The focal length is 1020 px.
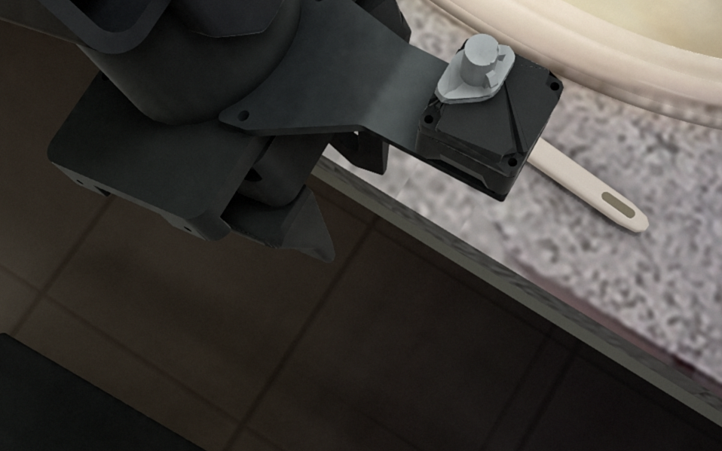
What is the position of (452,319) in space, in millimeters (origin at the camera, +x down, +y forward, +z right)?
(119, 1289, 115)

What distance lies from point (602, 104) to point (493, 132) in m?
0.295

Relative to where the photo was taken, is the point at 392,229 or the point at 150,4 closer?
the point at 150,4

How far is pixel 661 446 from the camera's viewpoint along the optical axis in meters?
1.268

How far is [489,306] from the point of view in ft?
4.254

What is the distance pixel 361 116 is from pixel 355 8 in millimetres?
35

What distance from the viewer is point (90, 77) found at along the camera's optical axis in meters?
1.335

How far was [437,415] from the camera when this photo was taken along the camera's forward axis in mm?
1256

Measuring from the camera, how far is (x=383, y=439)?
124.3 cm

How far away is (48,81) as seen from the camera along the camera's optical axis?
1.329m

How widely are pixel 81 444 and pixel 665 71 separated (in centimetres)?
69.1

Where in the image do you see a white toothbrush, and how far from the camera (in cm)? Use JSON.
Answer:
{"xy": [619, 214], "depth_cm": 48.2}

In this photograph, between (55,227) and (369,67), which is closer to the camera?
(369,67)

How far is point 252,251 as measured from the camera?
1.291 metres

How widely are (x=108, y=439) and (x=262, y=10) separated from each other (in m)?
0.803

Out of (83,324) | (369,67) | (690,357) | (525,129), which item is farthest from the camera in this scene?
(83,324)

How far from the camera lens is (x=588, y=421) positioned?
4.163 ft

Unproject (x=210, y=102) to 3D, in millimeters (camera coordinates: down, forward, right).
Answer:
(-33, 267, -40)
